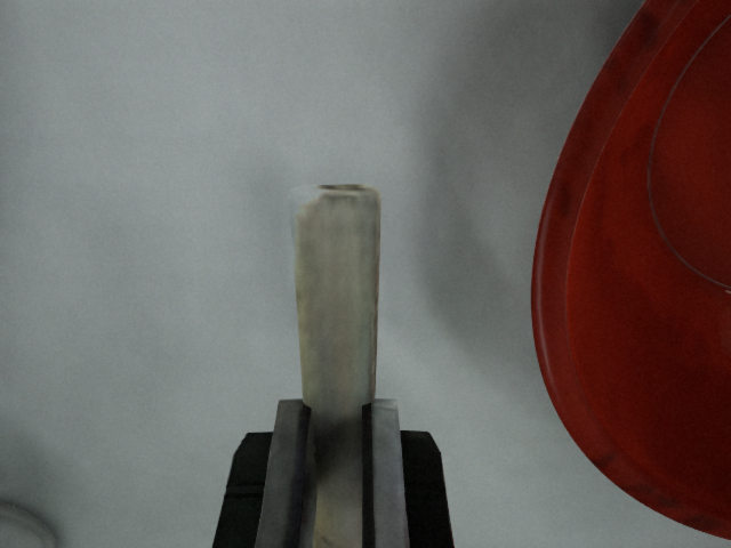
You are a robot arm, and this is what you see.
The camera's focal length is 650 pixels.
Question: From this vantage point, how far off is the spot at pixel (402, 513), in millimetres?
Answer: 98 millimetres, roughly.

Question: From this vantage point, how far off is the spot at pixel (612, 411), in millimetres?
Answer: 141 millimetres, roughly.

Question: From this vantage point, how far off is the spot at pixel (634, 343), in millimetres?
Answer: 160 millimetres, roughly.

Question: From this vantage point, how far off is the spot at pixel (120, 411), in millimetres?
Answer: 210 millimetres, roughly.

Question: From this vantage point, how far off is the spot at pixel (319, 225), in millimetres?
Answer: 96 millimetres, roughly.

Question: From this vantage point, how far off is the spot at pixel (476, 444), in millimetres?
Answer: 214 millimetres, roughly.

